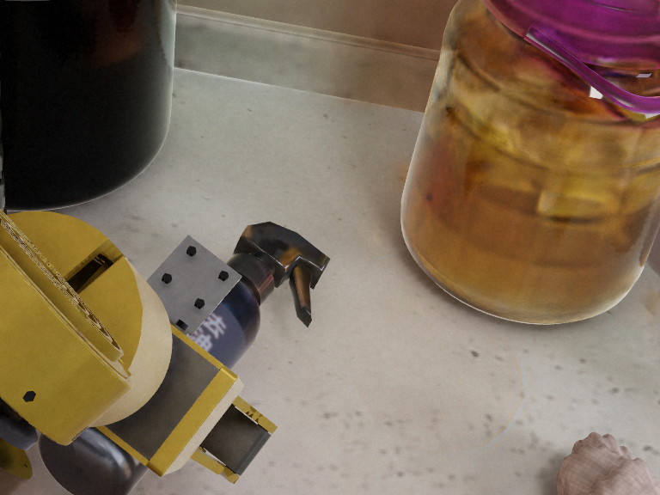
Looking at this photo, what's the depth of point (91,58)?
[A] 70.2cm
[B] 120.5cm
A
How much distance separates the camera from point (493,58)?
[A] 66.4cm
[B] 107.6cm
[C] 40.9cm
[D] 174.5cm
A
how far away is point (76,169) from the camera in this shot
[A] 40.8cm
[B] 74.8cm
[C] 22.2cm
B
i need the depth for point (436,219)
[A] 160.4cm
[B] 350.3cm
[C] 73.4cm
C
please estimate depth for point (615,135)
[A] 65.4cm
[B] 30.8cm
A
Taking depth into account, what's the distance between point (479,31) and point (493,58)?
2.1cm.
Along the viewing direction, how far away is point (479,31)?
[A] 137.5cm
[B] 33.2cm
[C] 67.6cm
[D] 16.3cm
C
